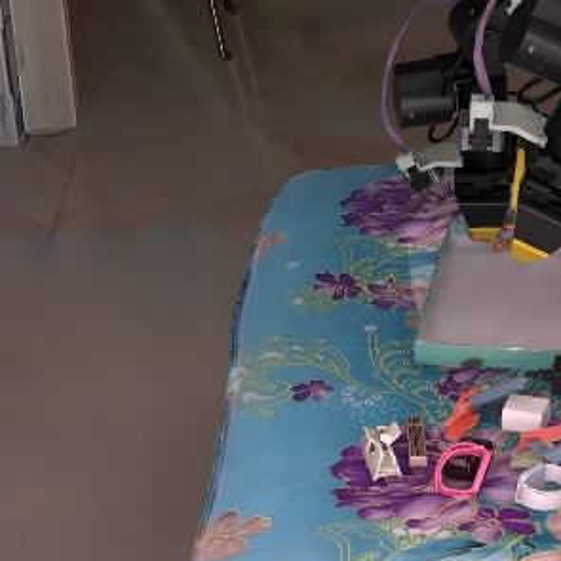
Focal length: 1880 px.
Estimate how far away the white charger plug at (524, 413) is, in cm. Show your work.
True span ≈ 5.4 cm
Endpoints: (498, 410), (549, 417)
Span in the image = √((549 − 498)² + (417 − 410)²) = 51 px
Depth = focal length × true span / span in the image = 1880 × 5.4 / 51 = 199.1 cm
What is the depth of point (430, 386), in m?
2.084
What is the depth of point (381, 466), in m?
1.941
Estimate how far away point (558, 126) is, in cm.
163.4
